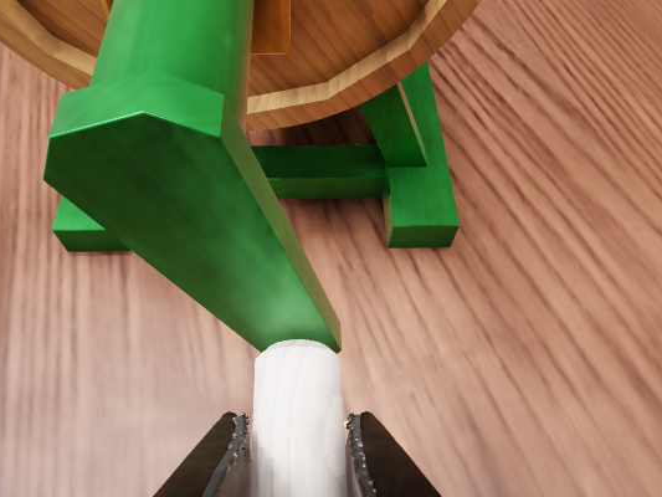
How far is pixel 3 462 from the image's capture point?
148mm

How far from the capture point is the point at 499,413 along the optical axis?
161 millimetres

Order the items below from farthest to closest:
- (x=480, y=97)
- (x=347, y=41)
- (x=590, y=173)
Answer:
1. (x=480, y=97)
2. (x=590, y=173)
3. (x=347, y=41)

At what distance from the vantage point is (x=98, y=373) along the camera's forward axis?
16.2 centimetres

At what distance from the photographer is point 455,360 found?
0.17m

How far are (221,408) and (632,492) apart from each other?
117 millimetres

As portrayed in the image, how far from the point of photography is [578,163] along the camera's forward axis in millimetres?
214

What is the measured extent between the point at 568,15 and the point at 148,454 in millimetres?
263

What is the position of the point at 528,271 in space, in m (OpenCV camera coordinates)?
(0.067, 0.008, 0.187)

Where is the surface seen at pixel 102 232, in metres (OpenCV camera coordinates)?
(-0.076, -0.005, 0.174)

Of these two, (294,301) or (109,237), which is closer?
(294,301)

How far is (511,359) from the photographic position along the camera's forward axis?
0.17 m

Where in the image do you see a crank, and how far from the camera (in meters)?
(169, 136), 0.049 meters

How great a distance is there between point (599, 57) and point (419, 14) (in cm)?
17.1

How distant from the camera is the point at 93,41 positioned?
11.7cm

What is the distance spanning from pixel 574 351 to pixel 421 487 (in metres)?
0.12

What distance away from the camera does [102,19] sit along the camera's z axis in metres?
0.11

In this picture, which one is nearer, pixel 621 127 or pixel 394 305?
pixel 394 305
